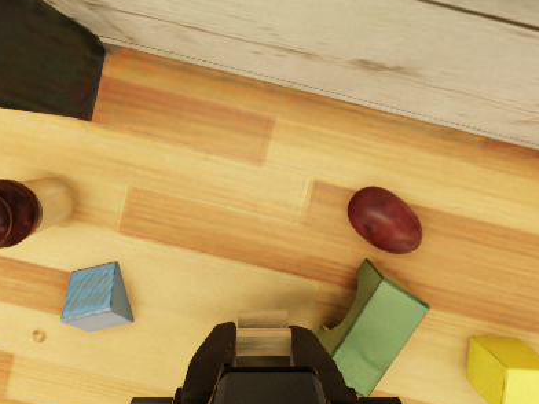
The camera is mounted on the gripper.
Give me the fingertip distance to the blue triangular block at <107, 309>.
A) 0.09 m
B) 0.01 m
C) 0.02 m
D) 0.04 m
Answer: A
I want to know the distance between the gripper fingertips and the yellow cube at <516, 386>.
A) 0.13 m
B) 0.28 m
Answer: A
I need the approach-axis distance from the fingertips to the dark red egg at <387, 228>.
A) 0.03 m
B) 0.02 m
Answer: B
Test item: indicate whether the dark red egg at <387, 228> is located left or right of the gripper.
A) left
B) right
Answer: B
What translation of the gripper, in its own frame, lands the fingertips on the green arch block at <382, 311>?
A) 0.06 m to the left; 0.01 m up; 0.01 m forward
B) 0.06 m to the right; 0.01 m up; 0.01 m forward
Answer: B
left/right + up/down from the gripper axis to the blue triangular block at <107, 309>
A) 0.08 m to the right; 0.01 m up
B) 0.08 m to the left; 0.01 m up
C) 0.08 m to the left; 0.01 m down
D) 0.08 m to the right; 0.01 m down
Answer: B
